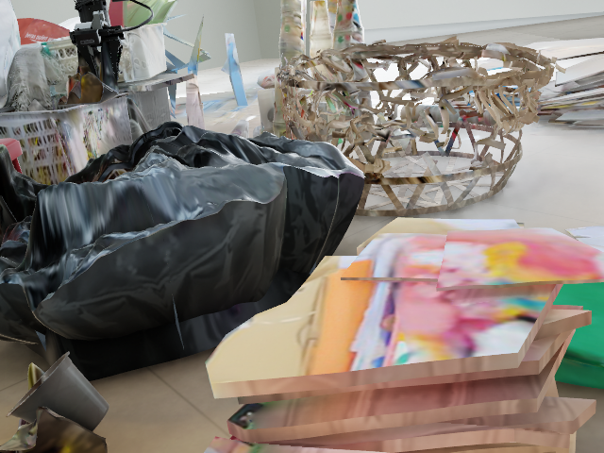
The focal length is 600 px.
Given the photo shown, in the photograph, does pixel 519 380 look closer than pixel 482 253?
Yes

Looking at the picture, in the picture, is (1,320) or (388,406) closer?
(388,406)

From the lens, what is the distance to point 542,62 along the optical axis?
1307 millimetres

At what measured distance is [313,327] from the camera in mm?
477

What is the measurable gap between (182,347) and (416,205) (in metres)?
0.642

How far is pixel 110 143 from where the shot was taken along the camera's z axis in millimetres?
1753

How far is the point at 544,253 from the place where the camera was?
0.508 metres

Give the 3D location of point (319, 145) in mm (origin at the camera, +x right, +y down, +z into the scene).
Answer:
(28, -131, 977)

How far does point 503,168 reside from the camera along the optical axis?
3.924 feet

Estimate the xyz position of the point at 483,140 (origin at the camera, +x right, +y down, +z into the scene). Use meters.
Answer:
(0.342, -0.163, 1.130)

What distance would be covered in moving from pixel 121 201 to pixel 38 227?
0.130m

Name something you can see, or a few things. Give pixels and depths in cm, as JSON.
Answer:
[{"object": "brown woven basket", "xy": [444, 77], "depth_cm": 109.2}]

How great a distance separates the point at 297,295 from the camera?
53.0cm

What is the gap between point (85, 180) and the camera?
126.9cm

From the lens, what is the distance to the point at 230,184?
798 millimetres

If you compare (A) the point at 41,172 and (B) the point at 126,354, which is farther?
(A) the point at 41,172

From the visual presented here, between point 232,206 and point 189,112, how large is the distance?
144.5 centimetres

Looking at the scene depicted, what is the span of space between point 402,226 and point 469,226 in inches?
2.78
